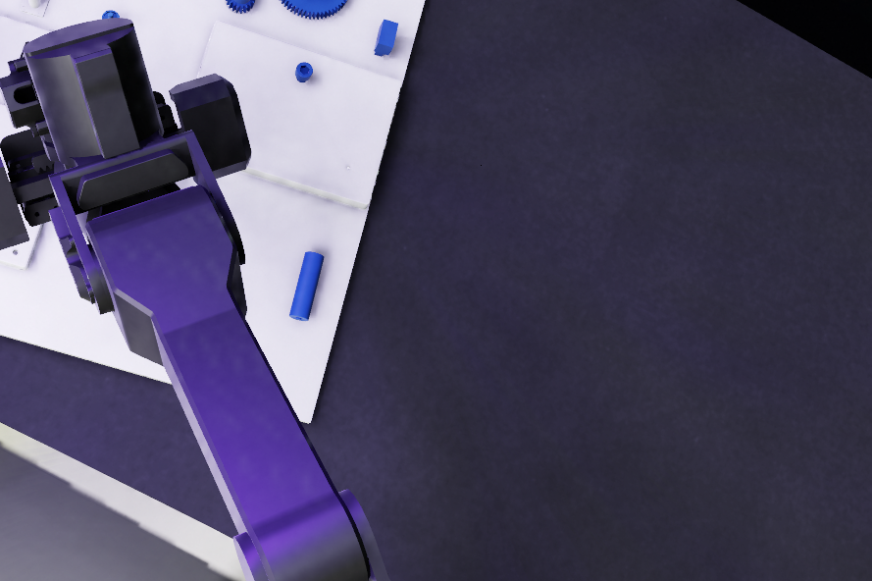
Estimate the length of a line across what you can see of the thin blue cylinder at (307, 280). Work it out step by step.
True size ≈ 5.1 cm
Opposite edges: (298, 319), (315, 252)
Apparent size = √((315 − 298)² + (319 − 252)²) = 69 px
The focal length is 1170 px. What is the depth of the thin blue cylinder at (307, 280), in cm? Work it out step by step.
Distance from the camera = focal length × true size / apparent size = 1170 × 5.1 / 69 = 86.5 cm
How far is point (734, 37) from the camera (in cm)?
100.3
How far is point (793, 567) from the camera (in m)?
0.905
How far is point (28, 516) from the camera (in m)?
1.326
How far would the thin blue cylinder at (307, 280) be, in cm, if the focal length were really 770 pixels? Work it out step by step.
Distance from the camera = focal length × true size / apparent size = 770 × 5.1 / 69 = 56.9 cm
